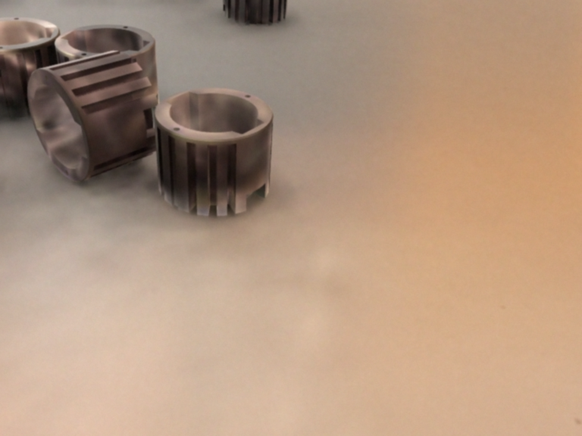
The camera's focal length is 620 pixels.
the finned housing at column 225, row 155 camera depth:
0.249m
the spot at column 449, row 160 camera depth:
0.320m
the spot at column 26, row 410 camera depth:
0.181m
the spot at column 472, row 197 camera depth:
0.293m
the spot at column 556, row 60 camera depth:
0.455m
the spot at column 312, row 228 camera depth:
0.264m
